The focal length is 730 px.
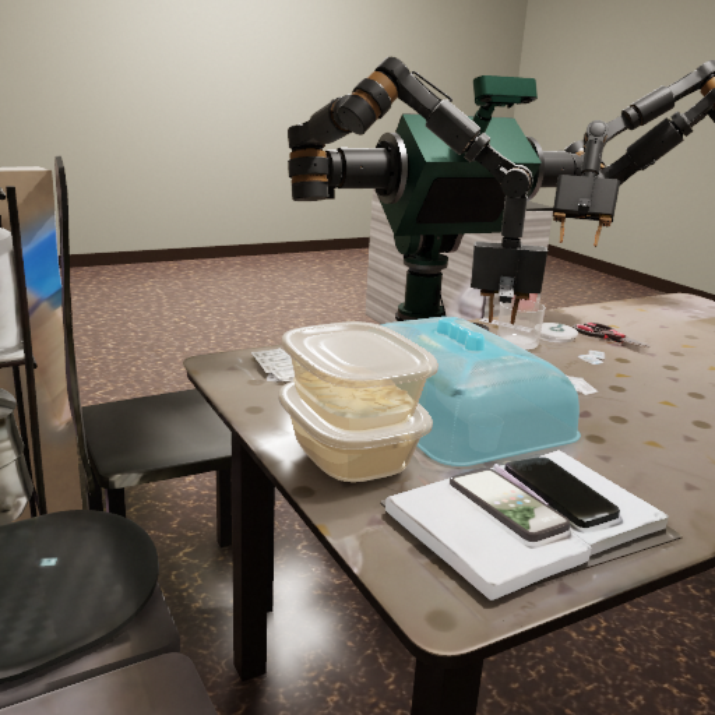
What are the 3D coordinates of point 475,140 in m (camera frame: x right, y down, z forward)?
(0.219, -0.402, 1.360)

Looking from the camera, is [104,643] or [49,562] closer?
[104,643]

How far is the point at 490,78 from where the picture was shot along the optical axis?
1.588 meters

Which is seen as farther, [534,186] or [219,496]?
[219,496]

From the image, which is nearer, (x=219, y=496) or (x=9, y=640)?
(x=9, y=640)

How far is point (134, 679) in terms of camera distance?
108.0 centimetres

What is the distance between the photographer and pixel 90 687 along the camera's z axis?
1061 mm

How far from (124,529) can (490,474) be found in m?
0.741

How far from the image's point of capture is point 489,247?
1.442m

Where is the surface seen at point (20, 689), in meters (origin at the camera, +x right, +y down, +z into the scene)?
(-0.485, 0.477, 1.056)

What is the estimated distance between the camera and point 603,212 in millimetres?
1719

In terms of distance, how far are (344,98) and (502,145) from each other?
508 mm

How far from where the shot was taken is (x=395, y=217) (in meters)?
1.834

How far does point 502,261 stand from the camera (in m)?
1.448

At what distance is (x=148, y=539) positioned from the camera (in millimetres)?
1360

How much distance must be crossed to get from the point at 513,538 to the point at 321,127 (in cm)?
95.7

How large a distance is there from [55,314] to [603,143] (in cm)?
132.8

